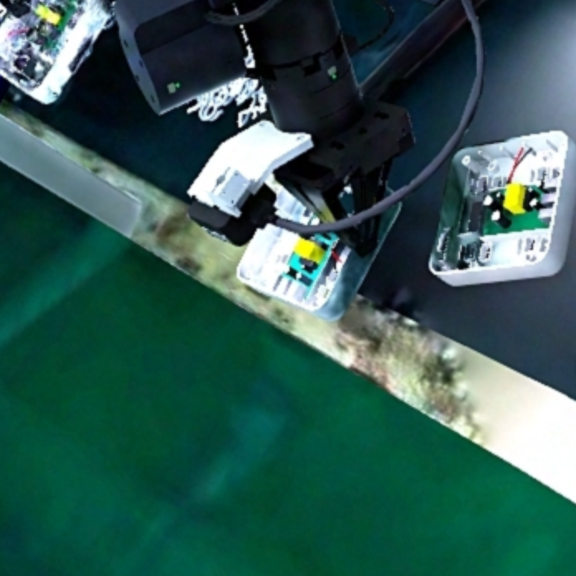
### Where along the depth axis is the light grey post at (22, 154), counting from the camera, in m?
1.50 m

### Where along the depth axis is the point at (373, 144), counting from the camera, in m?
1.21 m

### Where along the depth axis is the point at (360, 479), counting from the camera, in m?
1.32 m

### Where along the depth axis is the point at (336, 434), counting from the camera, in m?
1.35 m

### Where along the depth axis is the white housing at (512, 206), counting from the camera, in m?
1.30 m

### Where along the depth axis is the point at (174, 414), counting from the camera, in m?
1.47 m

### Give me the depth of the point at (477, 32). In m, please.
1.10 m

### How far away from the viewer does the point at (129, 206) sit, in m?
1.58 m

